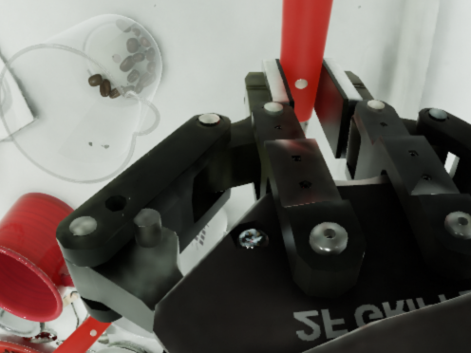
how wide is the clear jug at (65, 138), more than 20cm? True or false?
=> False
